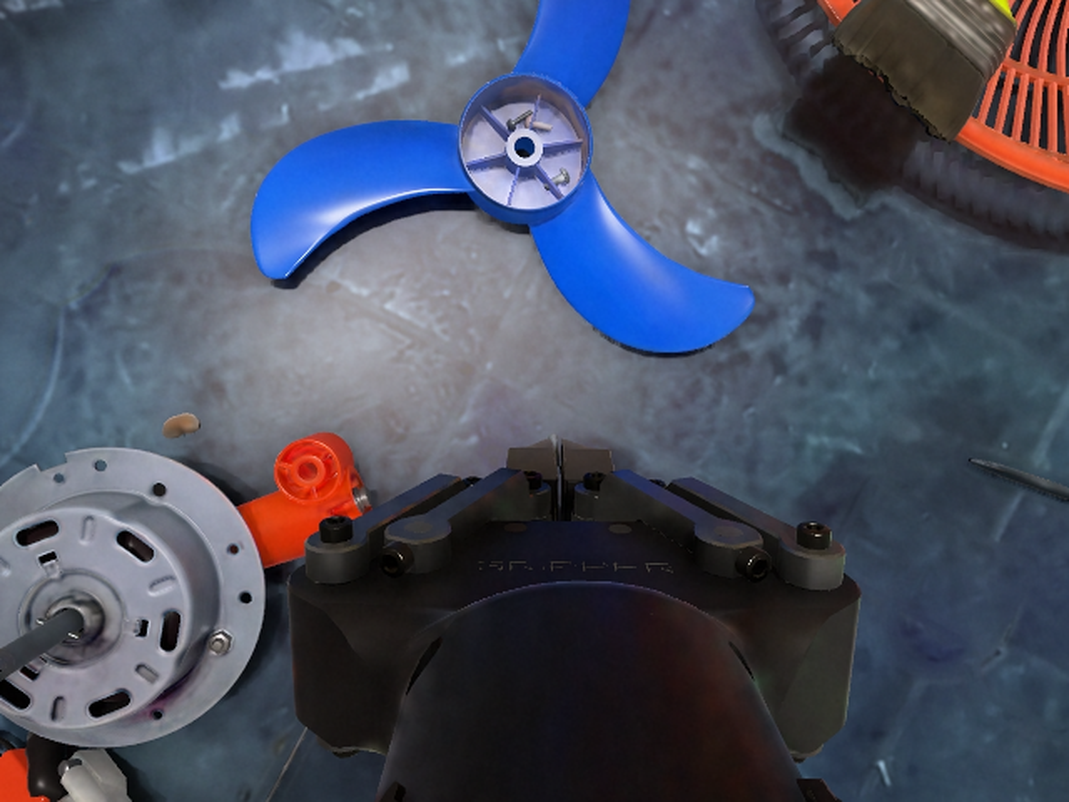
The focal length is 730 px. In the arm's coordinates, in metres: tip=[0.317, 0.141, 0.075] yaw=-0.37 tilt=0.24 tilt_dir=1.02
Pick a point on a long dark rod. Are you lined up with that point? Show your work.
Long dark rod: at (996, 470)
Going straight down, the gripper lands at: (542, 439)
Offset right in the picture ~ 0.186 m
Offset up in the picture ~ -0.012 m
Picture right, in the arm's axes = (cos(yaw), sin(yaw)) = (cos(-0.37), sin(-0.37)) = (0.932, -0.362)
Picture up, in the arm's axes = (-sin(yaw), cos(yaw)) = (0.362, 0.932)
Move = offset right * picture right + offset up * picture up = 0.186 * (0.932, -0.362) + (-0.012) * (0.362, 0.932) = (0.169, -0.079) m
Target = tip + move = (0.317, 0.141) + (0.169, -0.079) = (0.486, 0.062) m
Length of the move = sqrt(0.169**2 + (-0.079)**2) = 0.187 m
Lined up (within 0.02 m)? 0.187 >= 0.02, so no
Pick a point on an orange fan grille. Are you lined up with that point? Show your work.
Orange fan grille: at (1028, 161)
Going straight down, the gripper lands at: (542, 439)
Offset right in the picture ~ 0.163 m
Offset up in the picture ~ 0.099 m
Picture right, in the arm's axes = (cos(yaw), sin(yaw)) = (cos(-0.37), sin(-0.37)) = (0.932, -0.362)
Picture up, in the arm's axes = (-sin(yaw), cos(yaw)) = (0.362, 0.932)
Move = offset right * picture right + offset up * picture up = 0.163 * (0.932, -0.362) + 0.099 * (0.362, 0.932) = (0.188, 0.033) m
Target = tip + move = (0.317, 0.141) + (0.188, 0.033) = (0.505, 0.174) m
Length of the move = sqrt(0.188**2 + 0.033**2) = 0.191 m
Lined up (within 0.02 m)? 0.191 >= 0.02, so no
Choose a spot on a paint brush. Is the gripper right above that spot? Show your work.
Paint brush: at (882, 35)
Going straight down, the gripper lands at: (542, 439)
Offset right in the picture ~ 0.101 m
Offset up in the picture ~ 0.129 m
Picture right, in the arm's axes = (cos(yaw), sin(yaw)) = (cos(-0.37), sin(-0.37)) = (0.932, -0.362)
Picture up, in the arm's axes = (-sin(yaw), cos(yaw)) = (0.362, 0.932)
Move = offset right * picture right + offset up * picture up = 0.101 * (0.932, -0.362) + 0.129 * (0.362, 0.932) = (0.141, 0.084) m
Target = tip + move = (0.317, 0.141) + (0.141, 0.084) = (0.458, 0.225) m
Length of the move = sqrt(0.141**2 + 0.084**2) = 0.164 m
Lined up (within 0.02 m)? 0.164 >= 0.02, so no
